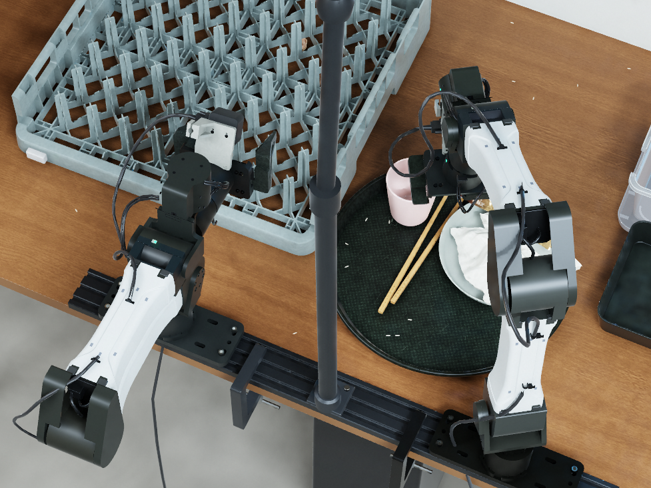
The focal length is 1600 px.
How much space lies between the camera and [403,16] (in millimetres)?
2529

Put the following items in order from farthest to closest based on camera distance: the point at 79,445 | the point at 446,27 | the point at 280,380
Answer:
1. the point at 446,27
2. the point at 280,380
3. the point at 79,445

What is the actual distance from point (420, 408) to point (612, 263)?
0.38 meters

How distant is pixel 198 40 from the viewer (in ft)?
8.28

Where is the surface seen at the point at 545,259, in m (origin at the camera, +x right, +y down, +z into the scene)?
(0.251, 0.018, 1.821)

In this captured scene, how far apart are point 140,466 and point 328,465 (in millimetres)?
439

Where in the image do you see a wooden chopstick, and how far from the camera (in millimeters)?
(416, 264), 2294 millimeters

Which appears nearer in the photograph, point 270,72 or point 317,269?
point 317,269

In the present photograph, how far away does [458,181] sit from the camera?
2086mm

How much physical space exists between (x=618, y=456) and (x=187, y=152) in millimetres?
708

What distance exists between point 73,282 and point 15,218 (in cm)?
14.3

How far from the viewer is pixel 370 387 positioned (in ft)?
7.18

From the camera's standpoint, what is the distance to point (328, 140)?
5.280 feet

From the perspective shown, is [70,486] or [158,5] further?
[70,486]

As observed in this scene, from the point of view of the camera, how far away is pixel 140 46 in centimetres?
244.6

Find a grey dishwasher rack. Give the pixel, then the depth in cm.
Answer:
(236, 220), 230.6 cm

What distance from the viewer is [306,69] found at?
2464mm

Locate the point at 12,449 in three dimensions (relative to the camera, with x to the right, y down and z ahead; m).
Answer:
(-0.578, 0.379, 2.947)

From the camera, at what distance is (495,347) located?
2234 millimetres
